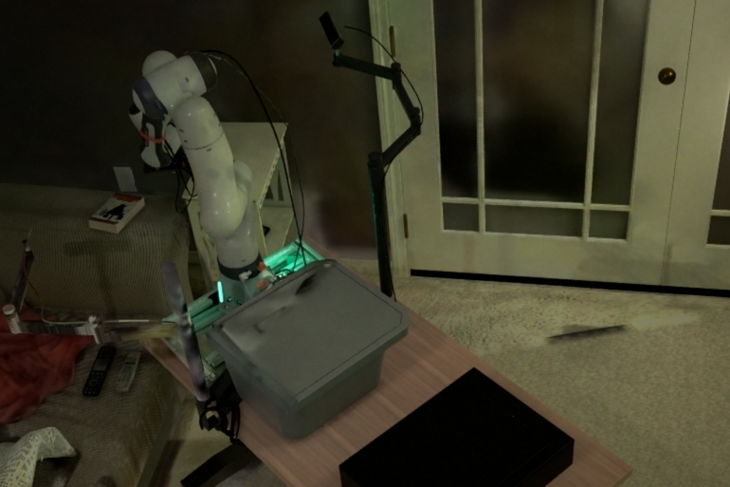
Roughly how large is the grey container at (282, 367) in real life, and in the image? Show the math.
Physical size ≈ 44.1 cm
Opposite edges: (238, 394), (381, 293)
Size in the image = √((381 - 238)² + (394 - 293)²) = 175 px
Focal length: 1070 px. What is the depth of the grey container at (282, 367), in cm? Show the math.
Depth = focal length × physical size / size in the image = 1070 × 44.1 / 175 = 269.6 cm
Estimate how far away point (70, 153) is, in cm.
411.9
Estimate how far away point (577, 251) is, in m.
3.867
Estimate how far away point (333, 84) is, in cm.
364.9
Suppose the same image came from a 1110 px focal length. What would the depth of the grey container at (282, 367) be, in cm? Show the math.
Depth = focal length × physical size / size in the image = 1110 × 44.1 / 175 = 279.7 cm
